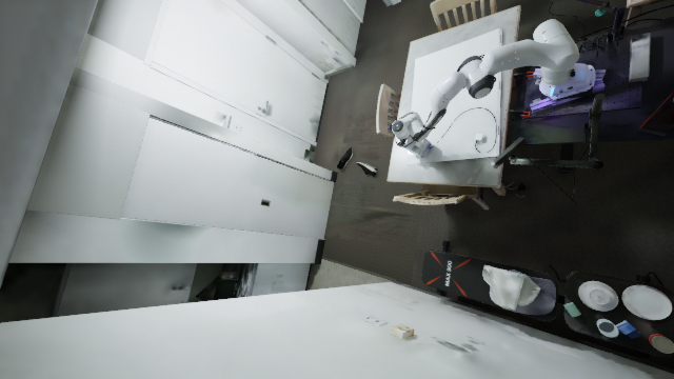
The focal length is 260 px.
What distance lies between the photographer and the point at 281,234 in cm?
278.6

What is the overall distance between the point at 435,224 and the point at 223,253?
1972 mm

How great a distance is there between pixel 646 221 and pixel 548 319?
912mm

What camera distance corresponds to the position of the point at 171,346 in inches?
31.17

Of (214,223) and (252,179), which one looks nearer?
(214,223)

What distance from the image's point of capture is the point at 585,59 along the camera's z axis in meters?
1.408

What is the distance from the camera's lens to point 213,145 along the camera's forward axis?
2.204 meters

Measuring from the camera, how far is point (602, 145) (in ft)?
5.989

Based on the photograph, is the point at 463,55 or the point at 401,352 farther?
the point at 463,55

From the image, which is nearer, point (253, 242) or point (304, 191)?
point (253, 242)

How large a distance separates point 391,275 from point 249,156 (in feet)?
6.030

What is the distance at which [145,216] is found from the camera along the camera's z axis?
73.66 inches

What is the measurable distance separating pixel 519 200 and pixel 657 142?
0.825 meters

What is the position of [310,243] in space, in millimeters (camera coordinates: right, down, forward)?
(-324, 654, 3111)

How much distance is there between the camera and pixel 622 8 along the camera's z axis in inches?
47.96

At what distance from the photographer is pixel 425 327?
4.535 ft

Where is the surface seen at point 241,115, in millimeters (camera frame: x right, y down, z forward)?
(-1085, -845, 2934)

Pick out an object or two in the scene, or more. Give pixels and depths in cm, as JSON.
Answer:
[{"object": "white cloth", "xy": [520, 290], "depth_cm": 151.6}, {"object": "white bowl", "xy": [590, 295], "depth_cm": 137.0}, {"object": "white plate", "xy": [651, 300], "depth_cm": 128.0}, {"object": "wooden chair", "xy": [385, 88], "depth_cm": 210.0}]
